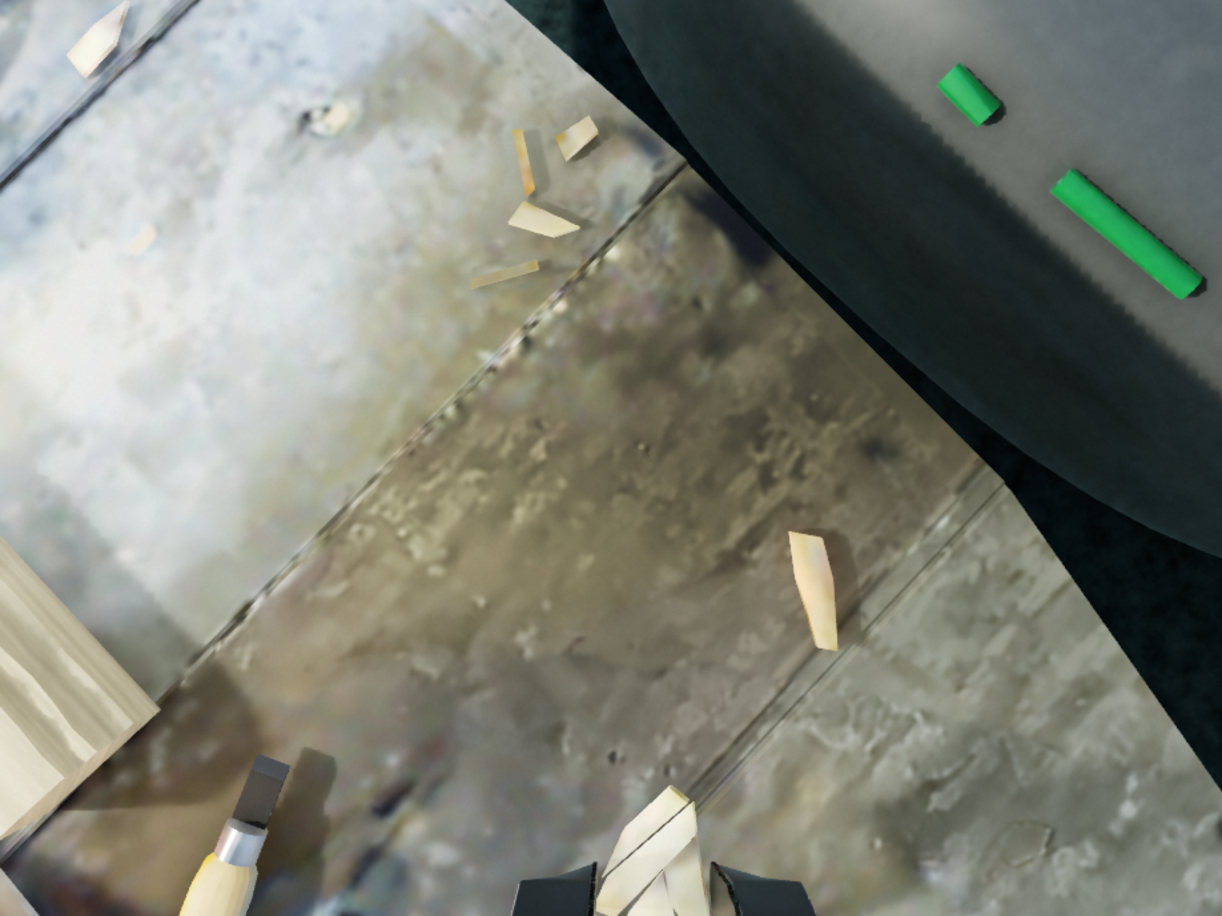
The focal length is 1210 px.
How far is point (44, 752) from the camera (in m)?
0.23
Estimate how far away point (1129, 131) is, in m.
0.29
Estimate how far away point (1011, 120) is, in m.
0.30
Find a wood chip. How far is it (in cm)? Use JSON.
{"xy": [103, 29], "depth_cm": 25.9}
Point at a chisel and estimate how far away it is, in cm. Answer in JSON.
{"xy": [248, 830], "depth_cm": 24.3}
